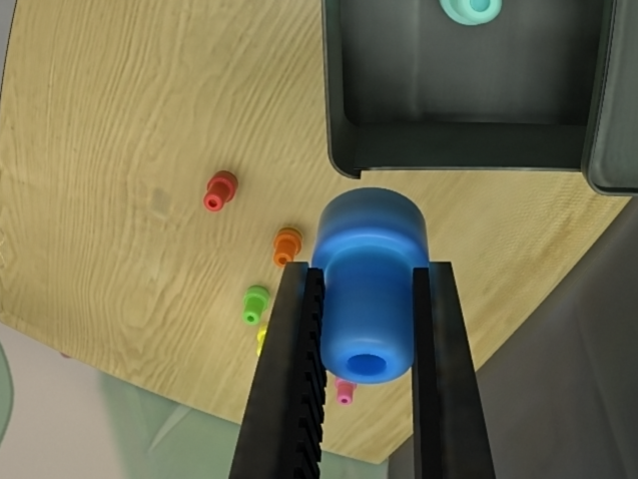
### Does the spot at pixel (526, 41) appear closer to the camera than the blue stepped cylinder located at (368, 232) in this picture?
no

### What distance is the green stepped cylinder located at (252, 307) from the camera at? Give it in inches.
about 19.0 in

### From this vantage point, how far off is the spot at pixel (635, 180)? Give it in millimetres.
about 173 mm

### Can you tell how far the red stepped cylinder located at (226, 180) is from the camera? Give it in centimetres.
about 42.4 cm

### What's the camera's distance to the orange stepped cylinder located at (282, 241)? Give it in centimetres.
about 44.6 cm

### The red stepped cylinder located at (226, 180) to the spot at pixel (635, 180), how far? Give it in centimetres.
about 33.0 cm

